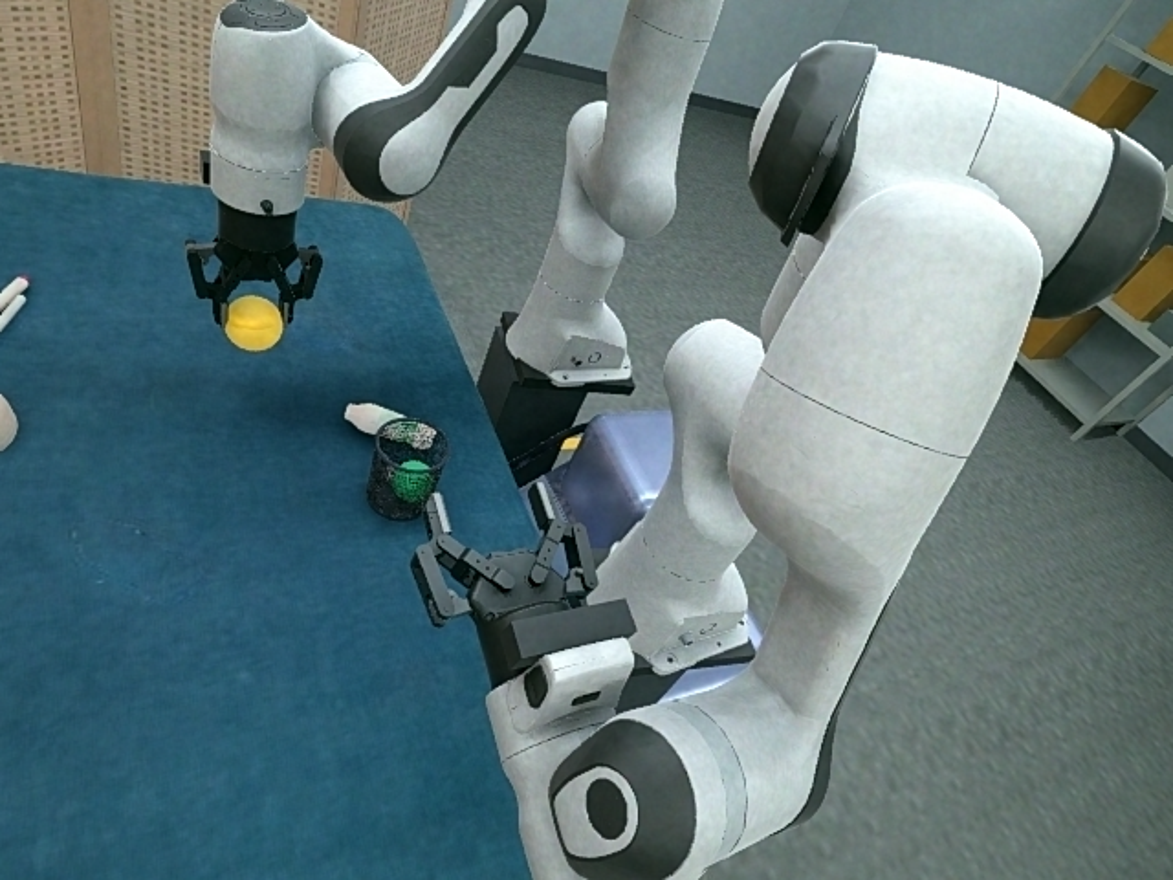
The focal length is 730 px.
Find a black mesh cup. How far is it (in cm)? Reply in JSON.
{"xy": [382, 499], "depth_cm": 88.6}
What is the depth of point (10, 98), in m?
1.34
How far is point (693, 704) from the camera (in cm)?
46.3
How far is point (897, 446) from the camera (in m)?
0.33
